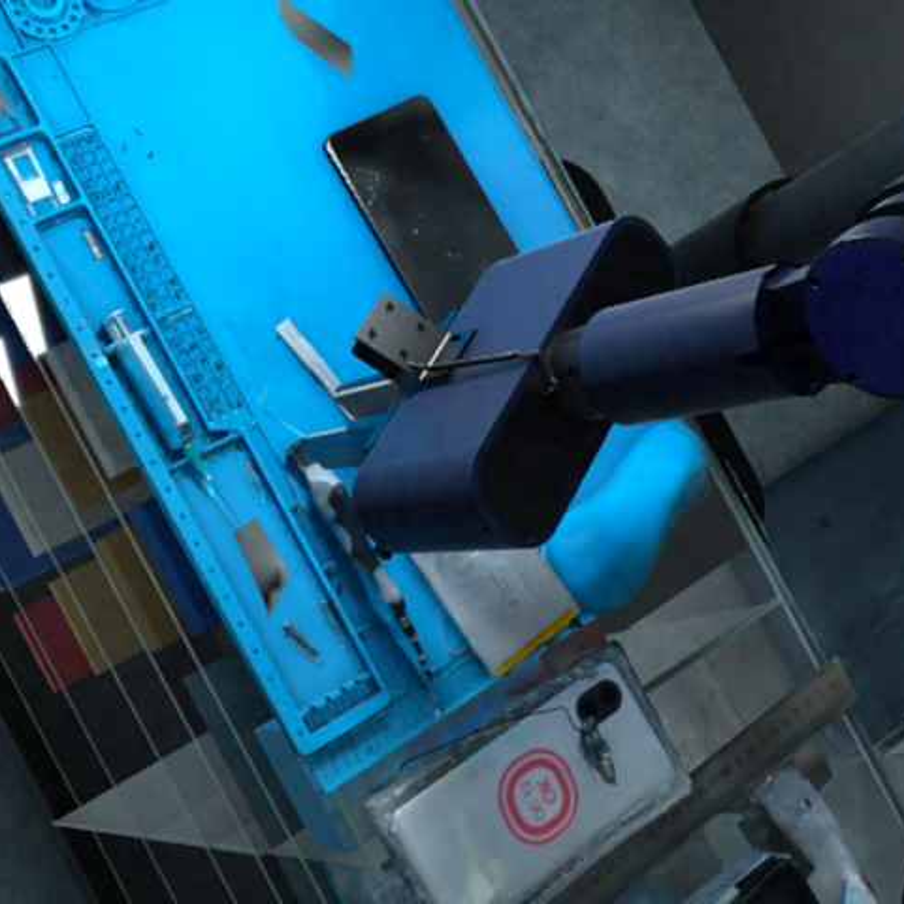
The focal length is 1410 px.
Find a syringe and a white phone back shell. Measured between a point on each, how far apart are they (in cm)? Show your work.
Syringe: pixel (138, 368), depth ~ 69.7 cm
White phone back shell: pixel (483, 829), depth ~ 71.5 cm
Offset across the image ~ 28.9 cm
Depth offset = 71.5 - 69.7 = 1.8 cm
Total distance = sqrt(offset across the image**2 + depth offset**2) = sqrt(28.9**2 + 1.8**2) = 29.0 cm
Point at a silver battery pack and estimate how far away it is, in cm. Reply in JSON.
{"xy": [522, 614], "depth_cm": 75.0}
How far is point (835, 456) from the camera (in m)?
2.328
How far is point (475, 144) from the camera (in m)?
0.815
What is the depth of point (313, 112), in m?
0.780
